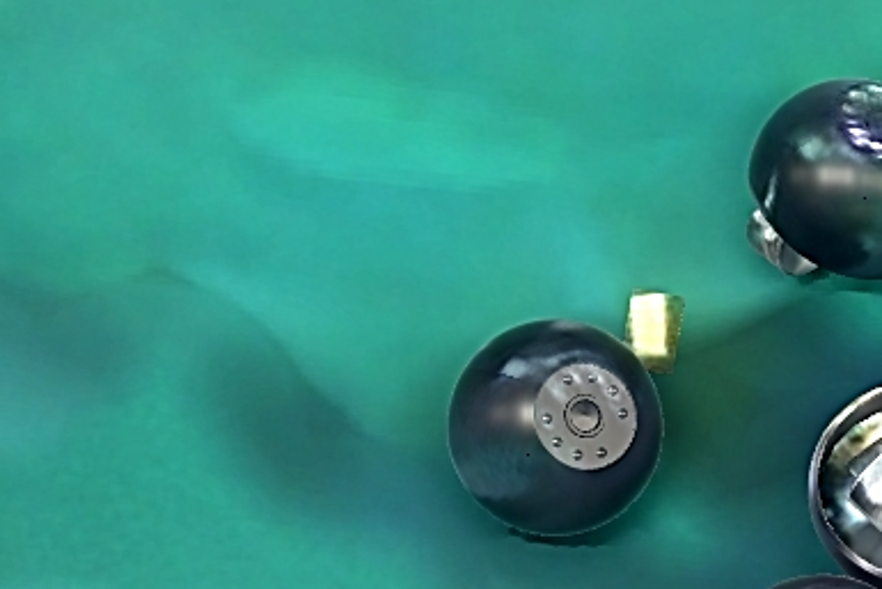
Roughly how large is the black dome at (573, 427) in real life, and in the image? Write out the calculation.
True size ≈ 7.4 cm
Edges: (446, 427), (664, 427)
Size in pixels = 664 − 446 = 218 px
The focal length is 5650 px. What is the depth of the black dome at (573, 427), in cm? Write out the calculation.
Distance = focal length × true size / size in pixels = 5650 × 7.4 / 218 = 191.8 cm
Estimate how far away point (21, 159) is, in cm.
200.3
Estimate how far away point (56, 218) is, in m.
1.993
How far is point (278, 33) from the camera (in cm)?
202.0
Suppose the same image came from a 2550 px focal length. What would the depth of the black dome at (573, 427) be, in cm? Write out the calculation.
Distance = focal length × true size / size in pixels = 2550 × 7.4 / 218 = 86.6 cm
